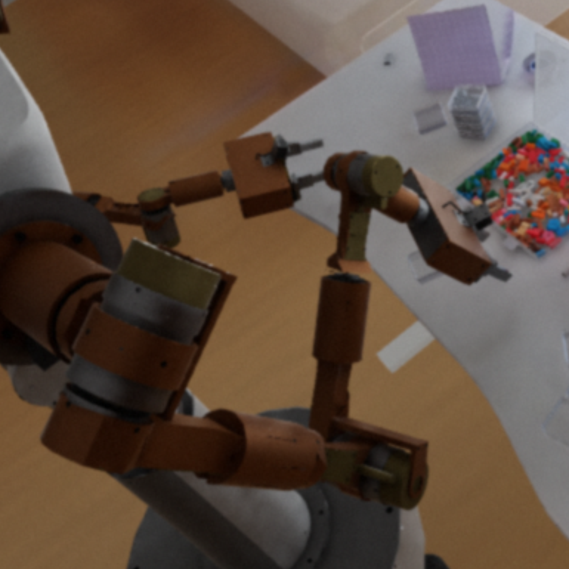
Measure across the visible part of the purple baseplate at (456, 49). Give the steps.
True size ≈ 14.4 cm
Opposite edges: (419, 57), (493, 42)
Size in pixels = √((493 - 419)² + (57 - 42)²) = 76 px
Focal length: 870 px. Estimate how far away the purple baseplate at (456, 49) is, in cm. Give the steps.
Depth = focal length · true size / size in pixels = 870 · 14.4 / 76 = 164.8 cm
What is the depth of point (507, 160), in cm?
143.2
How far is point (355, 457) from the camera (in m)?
0.95
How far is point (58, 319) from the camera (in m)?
0.69
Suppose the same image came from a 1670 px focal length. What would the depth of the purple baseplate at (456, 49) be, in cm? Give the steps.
Depth = focal length · true size / size in pixels = 1670 · 14.4 / 76 = 316.4 cm
